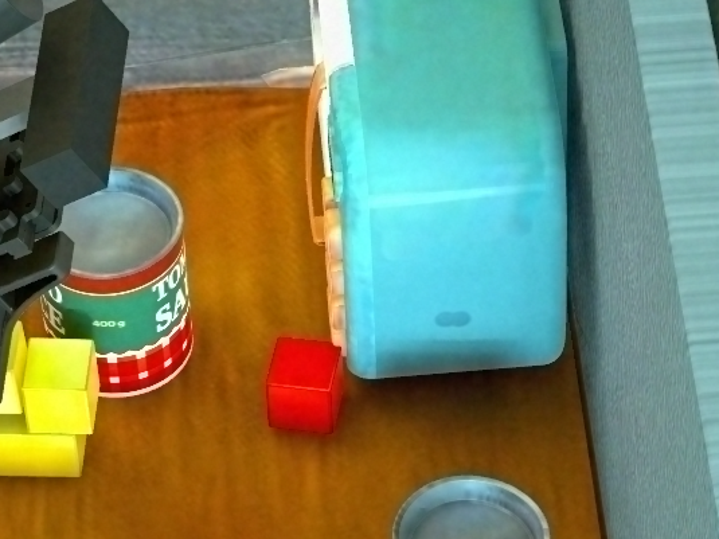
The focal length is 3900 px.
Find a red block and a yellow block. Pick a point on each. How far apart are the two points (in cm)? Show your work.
Red block: pixel (292, 372), depth ≈ 172.4 cm
Yellow block: pixel (73, 385), depth ≈ 168.5 cm
Gap in the image plane ≈ 9.4 cm
Depth gap = 172.4 − 168.5 = 3.9 cm
Total distance = √(gap in the image plane² + depth gap²) = √(9.4² + 3.9²) = 10.2 cm
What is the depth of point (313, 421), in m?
1.733
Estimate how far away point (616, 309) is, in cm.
159.9
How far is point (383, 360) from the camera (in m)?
1.717
